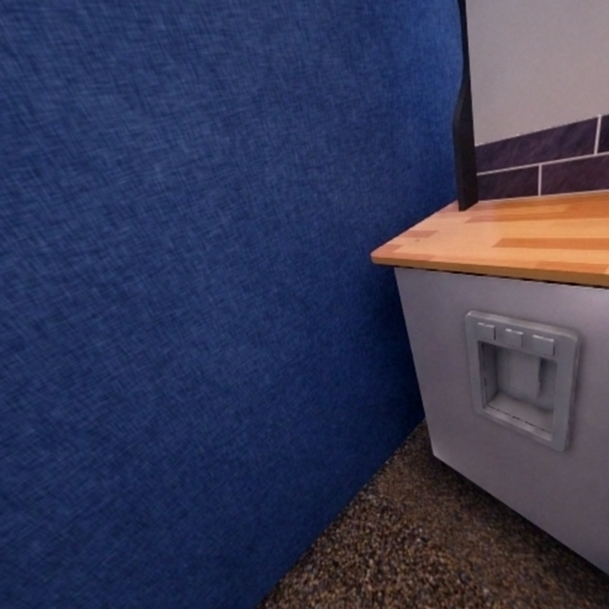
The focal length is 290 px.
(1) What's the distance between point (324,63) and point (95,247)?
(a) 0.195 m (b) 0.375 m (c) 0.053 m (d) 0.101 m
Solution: (b)
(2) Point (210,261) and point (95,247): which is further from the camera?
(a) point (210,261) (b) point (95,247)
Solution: (a)
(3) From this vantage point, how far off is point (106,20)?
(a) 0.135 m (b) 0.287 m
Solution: (b)
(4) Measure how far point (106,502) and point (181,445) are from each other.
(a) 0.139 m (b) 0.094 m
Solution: (b)
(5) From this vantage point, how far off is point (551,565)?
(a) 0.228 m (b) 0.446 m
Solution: (b)
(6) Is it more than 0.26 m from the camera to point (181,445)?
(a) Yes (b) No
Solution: (a)
